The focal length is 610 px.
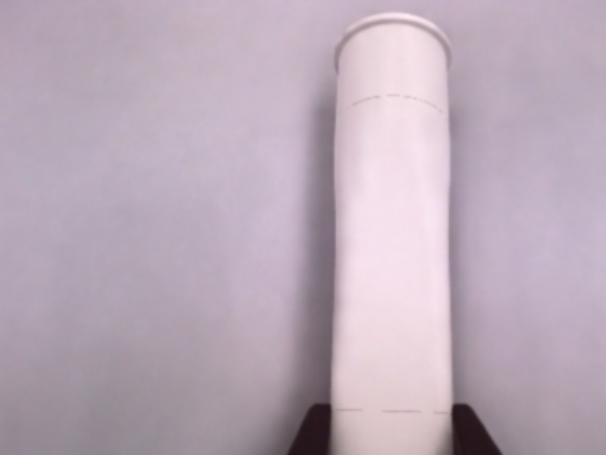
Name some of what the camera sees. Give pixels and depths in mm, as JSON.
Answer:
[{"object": "white tapered container", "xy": [414, 397], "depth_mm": 89}]

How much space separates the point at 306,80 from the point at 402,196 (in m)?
0.055

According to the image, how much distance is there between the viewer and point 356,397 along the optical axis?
0.295 ft

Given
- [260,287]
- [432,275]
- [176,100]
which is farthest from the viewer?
[176,100]

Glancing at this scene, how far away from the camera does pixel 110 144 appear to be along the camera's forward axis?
0.141 meters

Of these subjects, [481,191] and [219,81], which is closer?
[481,191]

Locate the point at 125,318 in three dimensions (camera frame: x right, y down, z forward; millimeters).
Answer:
(-33, 17, 120)

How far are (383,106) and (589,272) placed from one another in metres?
0.053

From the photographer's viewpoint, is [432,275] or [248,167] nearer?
[432,275]

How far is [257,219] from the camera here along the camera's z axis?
0.422 ft

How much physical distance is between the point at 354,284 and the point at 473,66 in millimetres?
76

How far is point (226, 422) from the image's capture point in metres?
0.109

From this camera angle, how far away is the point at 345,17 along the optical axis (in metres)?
0.156

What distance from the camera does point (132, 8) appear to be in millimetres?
163

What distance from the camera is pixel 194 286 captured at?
122 mm

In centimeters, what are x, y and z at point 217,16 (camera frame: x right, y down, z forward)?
(-2.2, -5.5, 16.0)

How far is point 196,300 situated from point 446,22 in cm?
9.4

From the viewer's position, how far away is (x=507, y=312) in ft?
0.373
